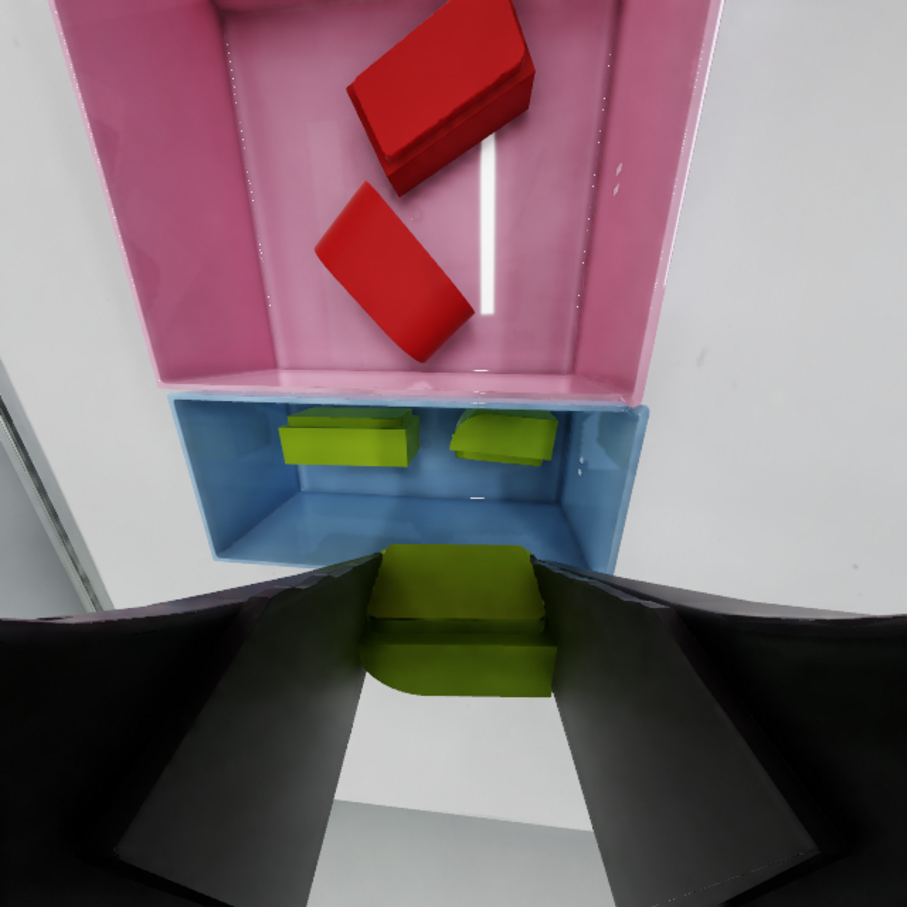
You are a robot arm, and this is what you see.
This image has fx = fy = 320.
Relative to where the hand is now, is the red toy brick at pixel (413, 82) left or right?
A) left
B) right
A
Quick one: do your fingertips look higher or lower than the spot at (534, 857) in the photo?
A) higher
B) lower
A
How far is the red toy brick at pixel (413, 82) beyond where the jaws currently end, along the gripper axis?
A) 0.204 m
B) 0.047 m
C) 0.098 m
C
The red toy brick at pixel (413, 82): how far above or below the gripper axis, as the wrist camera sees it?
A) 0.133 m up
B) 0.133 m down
A
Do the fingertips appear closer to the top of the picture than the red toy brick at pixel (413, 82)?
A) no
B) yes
A
